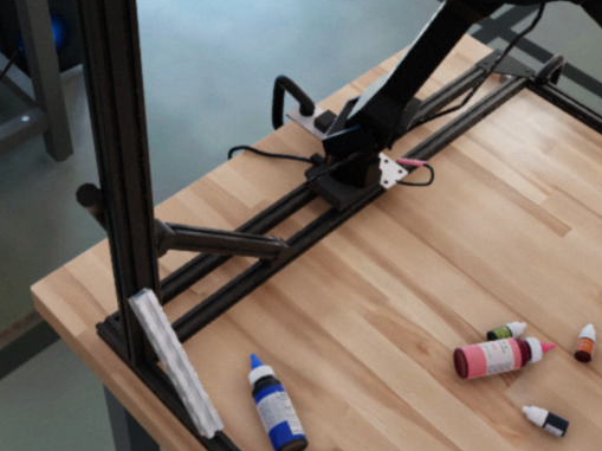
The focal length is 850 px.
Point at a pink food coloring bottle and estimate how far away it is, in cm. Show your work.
Pixel: (503, 350)
Opposite edges: (454, 365), (530, 349)
Apparent size = √((530 − 454)² + (365 − 349)²) = 78 px
True size ≈ 8.8 cm
Distance = focal length × true size / apparent size = 850 × 8.8 / 78 = 95.9 cm
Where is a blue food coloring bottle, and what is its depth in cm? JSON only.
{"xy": [282, 424], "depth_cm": 86.9}
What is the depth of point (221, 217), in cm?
109.3
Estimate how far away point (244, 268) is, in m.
1.041
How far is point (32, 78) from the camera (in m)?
1.960
